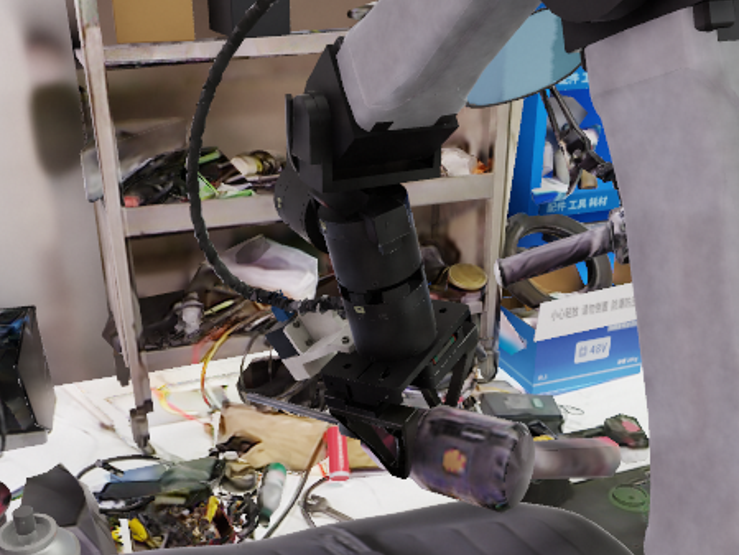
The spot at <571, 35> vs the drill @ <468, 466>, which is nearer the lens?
The spot at <571, 35> is closest.
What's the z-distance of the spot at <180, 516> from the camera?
The camera is 198.6 centimeters from the spot at <180, 516>.
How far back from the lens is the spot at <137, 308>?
It's roughly 217.6 centimeters from the lens.
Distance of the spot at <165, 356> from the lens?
The spot at <165, 356> sits about 225.3 centimeters away.
